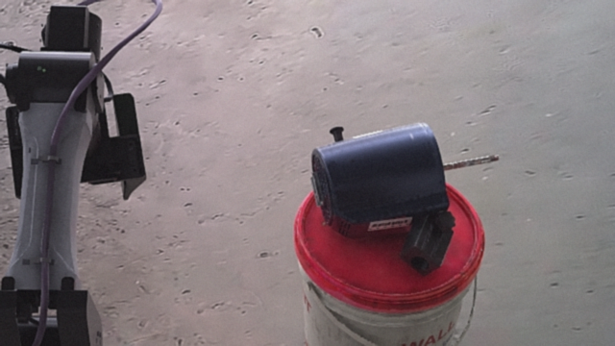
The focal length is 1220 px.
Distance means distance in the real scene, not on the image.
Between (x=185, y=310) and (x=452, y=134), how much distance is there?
0.55 metres

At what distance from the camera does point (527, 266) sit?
1760 mm

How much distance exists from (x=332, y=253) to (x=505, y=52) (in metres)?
0.82

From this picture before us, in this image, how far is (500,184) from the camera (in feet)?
6.18

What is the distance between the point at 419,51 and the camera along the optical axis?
2120 mm

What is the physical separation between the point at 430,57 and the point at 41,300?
118.4 centimetres

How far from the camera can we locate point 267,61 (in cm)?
208.6

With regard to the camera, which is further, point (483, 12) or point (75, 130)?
point (483, 12)

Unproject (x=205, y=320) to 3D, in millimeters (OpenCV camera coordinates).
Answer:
(-139, 201, 1667)

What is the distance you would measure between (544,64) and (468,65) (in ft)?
0.43

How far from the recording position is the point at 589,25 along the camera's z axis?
2.19m

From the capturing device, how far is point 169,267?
1735 mm

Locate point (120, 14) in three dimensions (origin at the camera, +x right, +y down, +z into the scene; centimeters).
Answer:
(-33.1, -28.0, 216.8)

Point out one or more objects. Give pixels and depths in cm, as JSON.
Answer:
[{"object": "fan motor", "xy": [436, 227], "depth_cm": 141.1}]

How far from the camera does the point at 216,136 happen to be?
1941mm

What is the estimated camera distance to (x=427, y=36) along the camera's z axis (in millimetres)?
2153

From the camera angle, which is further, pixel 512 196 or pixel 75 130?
pixel 512 196

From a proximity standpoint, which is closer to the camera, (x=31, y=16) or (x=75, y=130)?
(x=75, y=130)
